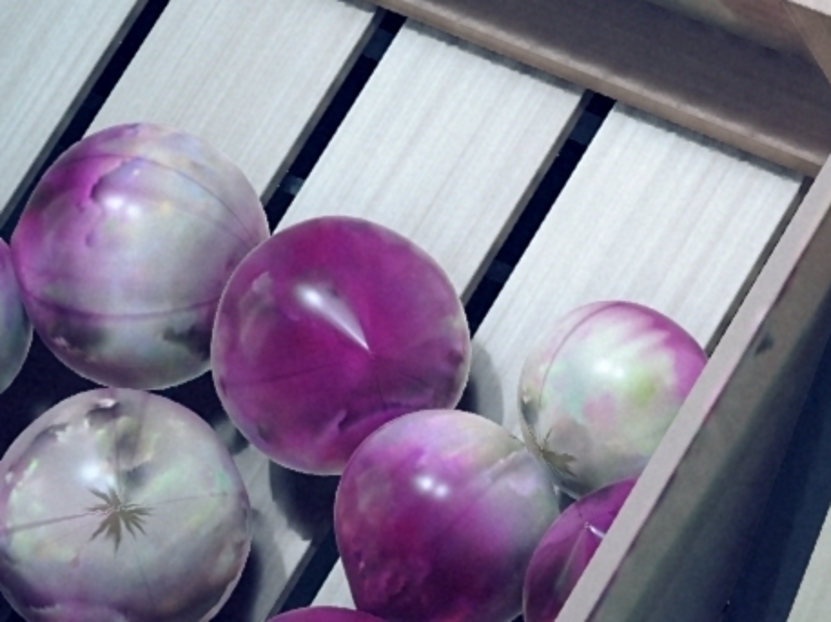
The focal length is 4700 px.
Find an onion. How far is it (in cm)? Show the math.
Position in the image: (351, 340)
Opposite edges: (223, 404), (446, 272)
Span in pixels = √((446 - 223)² + (404 - 272)²) = 259 px
True span ≈ 6.7 cm
Distance from the camera = focal length · true span / span in pixels = 4700 · 6.7 / 259 = 121.6 cm
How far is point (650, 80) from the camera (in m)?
1.269
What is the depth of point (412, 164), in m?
1.297
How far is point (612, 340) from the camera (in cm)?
118.8
